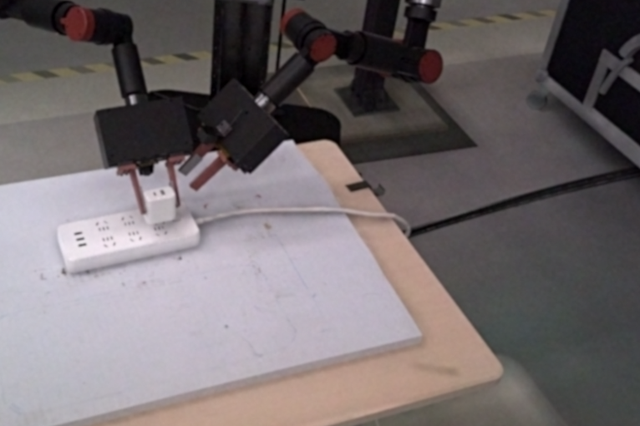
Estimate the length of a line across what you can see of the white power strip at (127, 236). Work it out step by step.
Physical span ≈ 23.5 cm
Endpoints: (61, 250), (202, 221)
Apparent span = √((202 - 61)² + (250 - 221)²) = 144 px
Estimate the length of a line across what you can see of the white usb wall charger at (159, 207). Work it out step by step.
Physical span ≈ 5.4 cm
Endpoints: (159, 187), (159, 222)
Apparent span = 222 - 187 = 35 px
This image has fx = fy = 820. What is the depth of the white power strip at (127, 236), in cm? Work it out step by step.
Depth = focal length × physical span / apparent span = 820 × 23.5 / 144 = 133.8 cm
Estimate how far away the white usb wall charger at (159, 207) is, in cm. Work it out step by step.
Depth = focal length × physical span / apparent span = 820 × 5.4 / 35 = 126.5 cm
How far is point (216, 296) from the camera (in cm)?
124.1
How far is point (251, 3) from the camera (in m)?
1.950
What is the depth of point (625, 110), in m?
2.485
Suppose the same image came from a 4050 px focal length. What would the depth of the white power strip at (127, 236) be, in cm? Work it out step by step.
Depth = focal length × physical span / apparent span = 4050 × 23.5 / 144 = 660.9 cm
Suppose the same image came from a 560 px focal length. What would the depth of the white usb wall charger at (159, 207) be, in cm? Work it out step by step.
Depth = focal length × physical span / apparent span = 560 × 5.4 / 35 = 86.4 cm
